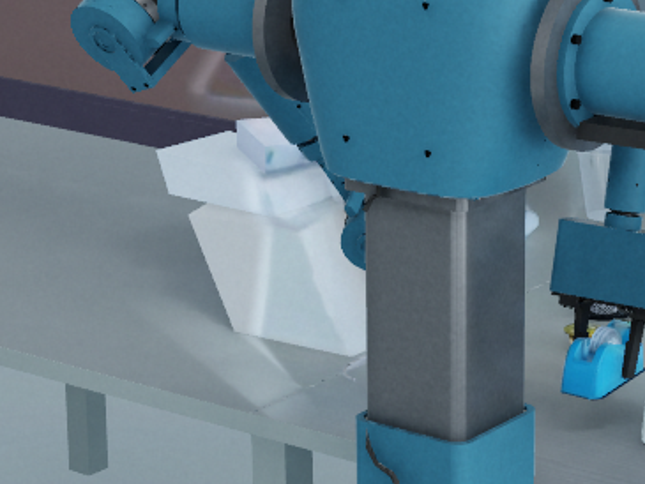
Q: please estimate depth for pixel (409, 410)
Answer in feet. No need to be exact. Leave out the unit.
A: 9
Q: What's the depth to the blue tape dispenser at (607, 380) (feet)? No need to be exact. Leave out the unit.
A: 10
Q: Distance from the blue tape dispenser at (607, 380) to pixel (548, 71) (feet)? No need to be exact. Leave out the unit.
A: 2
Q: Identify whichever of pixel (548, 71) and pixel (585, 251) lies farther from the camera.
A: pixel (585, 251)
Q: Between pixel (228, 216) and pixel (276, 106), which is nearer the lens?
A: pixel (276, 106)
